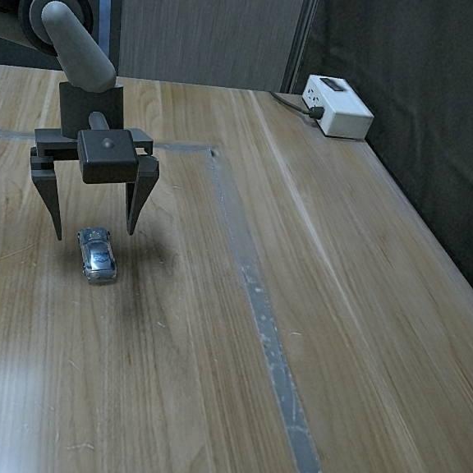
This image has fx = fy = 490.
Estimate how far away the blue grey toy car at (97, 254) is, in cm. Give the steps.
Real size ≈ 2.9 cm
Edge pixels: (82, 257), (111, 252)
Size in pixels = √((111 - 82)² + (257 - 252)²) = 29 px
Distance from the camera = focal length · real size / size in pixels = 490 · 2.9 / 29 = 49.0 cm
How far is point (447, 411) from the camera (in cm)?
44.6
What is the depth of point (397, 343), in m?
0.497
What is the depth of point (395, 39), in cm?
79.3
